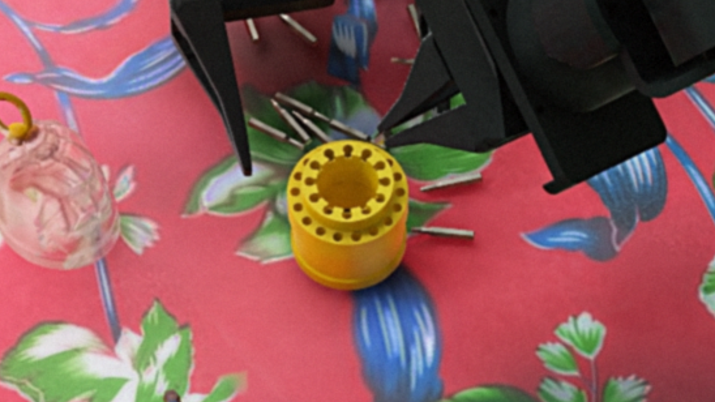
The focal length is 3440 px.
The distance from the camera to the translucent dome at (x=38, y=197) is 1.42m.
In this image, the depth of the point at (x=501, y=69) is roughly 1.28m.
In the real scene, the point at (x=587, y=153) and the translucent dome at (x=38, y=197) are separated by 0.26m, point to point.
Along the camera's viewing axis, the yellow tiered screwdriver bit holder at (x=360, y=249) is 1.42m out.
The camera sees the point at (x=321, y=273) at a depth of 1.45m.
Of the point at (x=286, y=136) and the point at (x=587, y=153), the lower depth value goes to the point at (x=587, y=153).
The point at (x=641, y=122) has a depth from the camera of 1.32m.
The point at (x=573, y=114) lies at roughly 1.29m from the camera.
